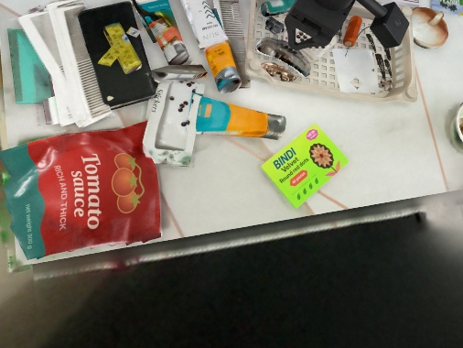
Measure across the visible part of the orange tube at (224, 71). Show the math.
Physical span ≈ 8.1 cm
Endpoints: (214, 42), (231, 92)
Apparent span = √((231 − 214)² + (92 − 42)²) = 53 px
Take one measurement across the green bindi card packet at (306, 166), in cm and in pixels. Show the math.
Physical span ≈ 7.9 cm
Endpoints: (287, 144), (322, 185)
Apparent span = √((322 − 287)² + (185 − 144)²) = 54 px
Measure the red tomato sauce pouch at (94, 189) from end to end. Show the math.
Physical span ≈ 20.2 cm
Endpoints: (4, 205), (158, 179)
Apparent span = √((158 − 4)² + (205 − 179)²) = 156 px
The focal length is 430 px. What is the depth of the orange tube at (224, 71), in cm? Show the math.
Distance = focal length × physical span / apparent span = 430 × 8.1 / 53 = 65.7 cm
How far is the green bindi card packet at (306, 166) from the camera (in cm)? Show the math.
Distance = focal length × physical span / apparent span = 430 × 7.9 / 54 = 62.9 cm
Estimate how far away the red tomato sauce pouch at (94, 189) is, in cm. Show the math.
Distance = focal length × physical span / apparent span = 430 × 20.2 / 156 = 55.7 cm
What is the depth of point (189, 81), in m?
0.654
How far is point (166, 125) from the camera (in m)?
0.625
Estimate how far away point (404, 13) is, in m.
0.710
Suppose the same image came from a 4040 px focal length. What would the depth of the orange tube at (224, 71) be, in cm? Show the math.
Distance = focal length × physical span / apparent span = 4040 × 8.1 / 53 = 617.4 cm
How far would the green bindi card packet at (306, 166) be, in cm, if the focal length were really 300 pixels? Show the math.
Distance = focal length × physical span / apparent span = 300 × 7.9 / 54 = 43.9 cm
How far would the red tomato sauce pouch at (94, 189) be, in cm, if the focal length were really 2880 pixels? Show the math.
Distance = focal length × physical span / apparent span = 2880 × 20.2 / 156 = 372.9 cm
